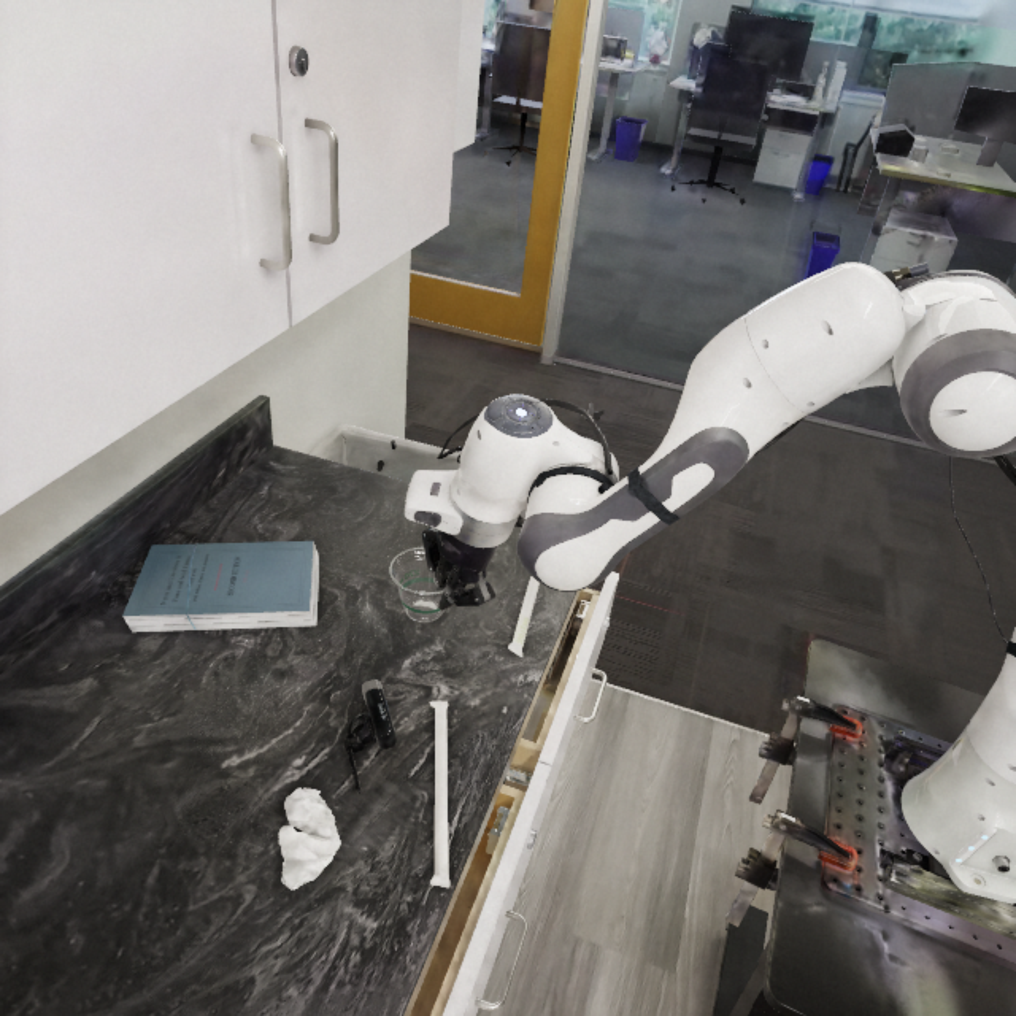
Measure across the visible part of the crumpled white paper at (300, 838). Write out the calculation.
Physical size: about 5.9 cm
Endpoints: (278, 840), (339, 835)
Apparent size = sqrt((339 - 278)^2 + (840 - 835)^2) = 61 px
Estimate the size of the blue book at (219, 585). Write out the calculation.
Physical size: about 24.1 cm
Endpoints: (133, 588), (318, 582)
Apparent size = sqrt((318 - 133)^2 + (588 - 582)^2) = 185 px
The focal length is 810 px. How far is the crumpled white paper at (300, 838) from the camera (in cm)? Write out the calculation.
Distance = focal length * physical size / apparent size = 810 * 5.9 / 61 = 78.3 cm
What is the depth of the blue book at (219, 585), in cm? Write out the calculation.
Distance = focal length * physical size / apparent size = 810 * 24.1 / 185 = 105.5 cm
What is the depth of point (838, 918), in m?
0.908
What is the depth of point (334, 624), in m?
1.102
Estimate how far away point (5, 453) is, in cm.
50.3
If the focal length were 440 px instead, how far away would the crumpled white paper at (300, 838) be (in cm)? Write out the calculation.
Distance = focal length * physical size / apparent size = 440 * 5.9 / 61 = 42.6 cm
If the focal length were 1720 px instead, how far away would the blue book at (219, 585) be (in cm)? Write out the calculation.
Distance = focal length * physical size / apparent size = 1720 * 24.1 / 185 = 224.1 cm
